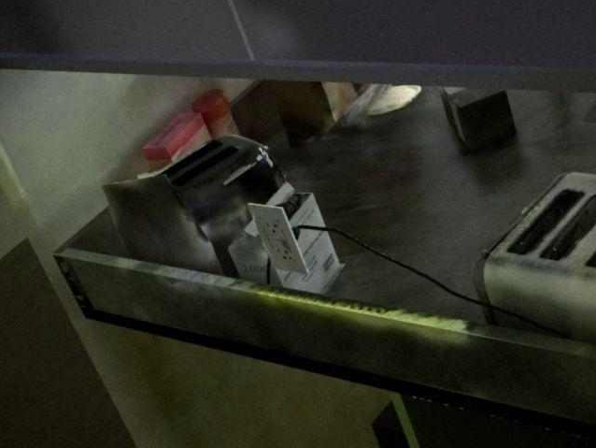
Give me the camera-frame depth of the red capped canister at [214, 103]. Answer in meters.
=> 2.29
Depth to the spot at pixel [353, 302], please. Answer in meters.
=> 1.73
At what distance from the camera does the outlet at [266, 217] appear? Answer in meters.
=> 1.71
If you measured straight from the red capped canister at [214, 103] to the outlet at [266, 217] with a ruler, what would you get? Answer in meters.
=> 0.62
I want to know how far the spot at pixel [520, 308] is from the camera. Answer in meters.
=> 1.56
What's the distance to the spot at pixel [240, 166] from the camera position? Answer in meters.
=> 2.01
